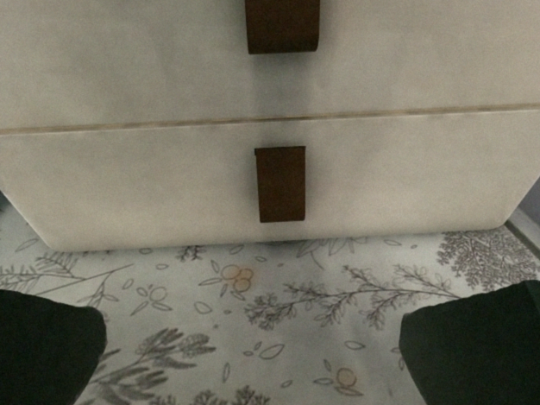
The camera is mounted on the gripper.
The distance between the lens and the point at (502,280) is 0.165 meters.
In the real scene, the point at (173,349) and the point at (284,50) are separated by 0.128 meters, point to point.
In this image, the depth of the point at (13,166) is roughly 0.138 meters.
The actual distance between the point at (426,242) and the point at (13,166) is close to 0.201 meters.
